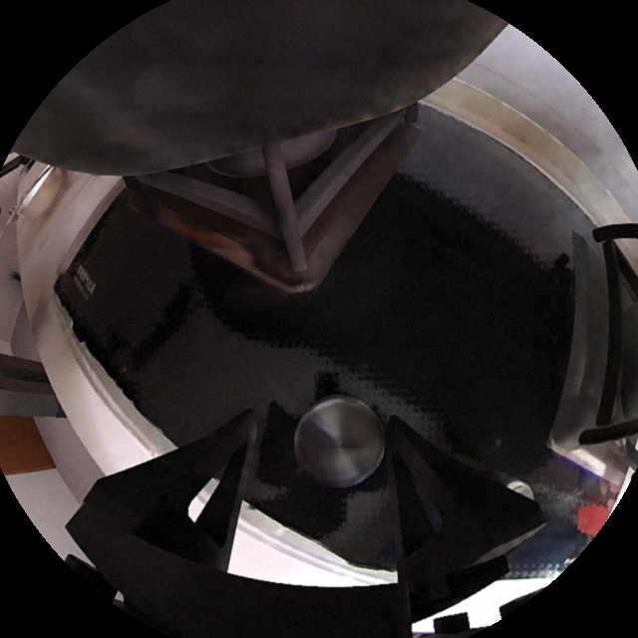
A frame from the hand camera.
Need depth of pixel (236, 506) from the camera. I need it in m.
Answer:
0.073 metres
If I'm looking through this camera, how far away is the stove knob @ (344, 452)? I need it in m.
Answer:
0.081 metres
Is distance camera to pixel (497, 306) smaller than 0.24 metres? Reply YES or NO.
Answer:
YES
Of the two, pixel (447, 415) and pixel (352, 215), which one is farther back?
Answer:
Pixel (352, 215)
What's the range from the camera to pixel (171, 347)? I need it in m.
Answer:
0.133 metres
